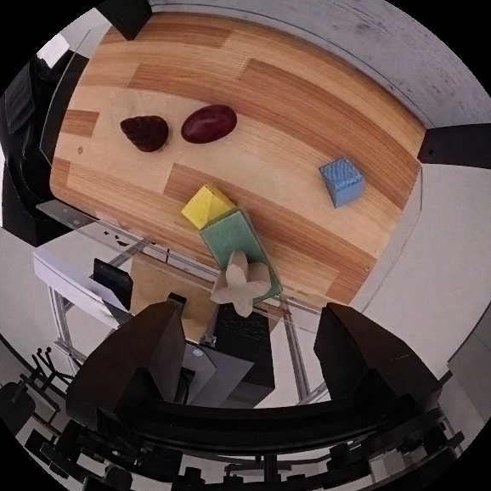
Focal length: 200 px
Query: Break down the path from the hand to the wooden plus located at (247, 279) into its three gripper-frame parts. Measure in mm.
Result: left: 1 mm, up: 5 mm and forward: 33 mm
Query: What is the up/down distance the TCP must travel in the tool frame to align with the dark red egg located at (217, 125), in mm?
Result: up: 104 mm
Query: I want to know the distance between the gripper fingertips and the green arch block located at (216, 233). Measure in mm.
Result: 63 mm
